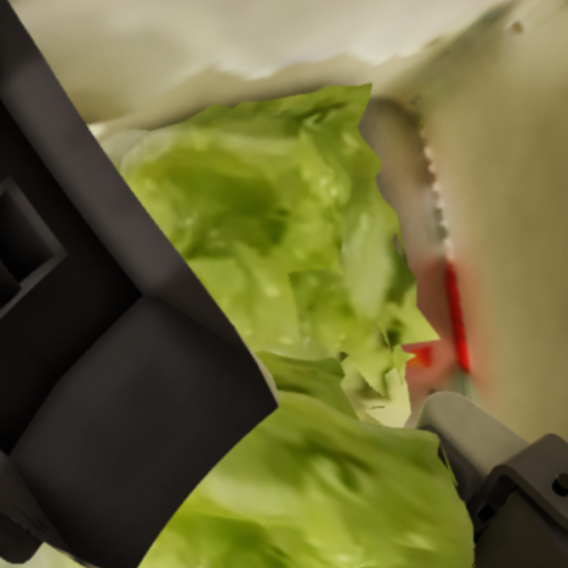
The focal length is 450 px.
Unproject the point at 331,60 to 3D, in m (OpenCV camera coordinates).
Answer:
(0.012, -0.057, 0.104)

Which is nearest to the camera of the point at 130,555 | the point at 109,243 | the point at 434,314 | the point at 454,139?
the point at 130,555

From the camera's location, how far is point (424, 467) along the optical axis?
7.9 centimetres

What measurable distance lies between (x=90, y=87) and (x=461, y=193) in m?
0.107

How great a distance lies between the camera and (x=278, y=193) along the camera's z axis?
0.404ft

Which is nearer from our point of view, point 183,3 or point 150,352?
point 150,352

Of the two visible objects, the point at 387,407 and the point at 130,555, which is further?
the point at 387,407

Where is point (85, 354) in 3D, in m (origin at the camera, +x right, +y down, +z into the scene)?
(-0.017, 0.006, 0.035)

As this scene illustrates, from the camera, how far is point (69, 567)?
0.082m

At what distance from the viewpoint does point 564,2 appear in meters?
0.063

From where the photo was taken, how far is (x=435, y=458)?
0.256ft

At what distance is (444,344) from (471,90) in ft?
0.300

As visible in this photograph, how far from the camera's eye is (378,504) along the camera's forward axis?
3.28 inches

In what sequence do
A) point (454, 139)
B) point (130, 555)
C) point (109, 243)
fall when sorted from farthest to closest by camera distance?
point (454, 139) > point (109, 243) > point (130, 555)

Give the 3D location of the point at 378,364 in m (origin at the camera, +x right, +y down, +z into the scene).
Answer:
(0.029, 0.024, 0.133)

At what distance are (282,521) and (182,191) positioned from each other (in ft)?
0.322

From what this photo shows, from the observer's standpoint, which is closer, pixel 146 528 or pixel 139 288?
pixel 146 528

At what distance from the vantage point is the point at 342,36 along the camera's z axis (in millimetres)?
90

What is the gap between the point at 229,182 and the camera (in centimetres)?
12.7

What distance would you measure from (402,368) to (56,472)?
12.1 cm

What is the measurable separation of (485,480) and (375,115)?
119mm

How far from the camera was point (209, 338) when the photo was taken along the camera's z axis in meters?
0.025
